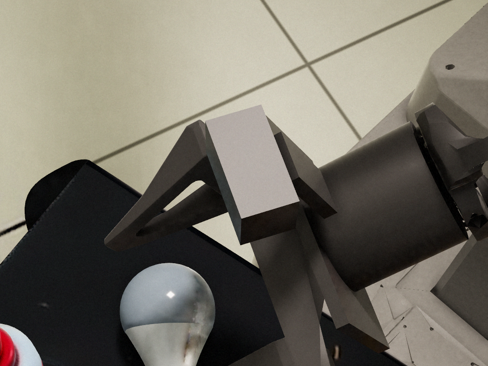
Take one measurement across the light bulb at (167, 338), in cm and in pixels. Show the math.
Physical size ≈ 4.8 cm
Opposite edges: (121, 323), (201, 350)
Size in pixels = √((201 − 121)² + (350 − 323)²) = 84 px
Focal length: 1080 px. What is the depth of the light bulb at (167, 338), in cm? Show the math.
Distance = focal length × physical size ÷ size in pixels = 1080 × 4.8 ÷ 84 = 61.7 cm
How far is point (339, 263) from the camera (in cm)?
45.6
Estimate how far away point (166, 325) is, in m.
0.590
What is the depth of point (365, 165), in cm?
45.2
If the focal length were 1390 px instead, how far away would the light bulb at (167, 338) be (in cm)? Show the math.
Distance = focal length × physical size ÷ size in pixels = 1390 × 4.8 ÷ 84 = 79.4 cm
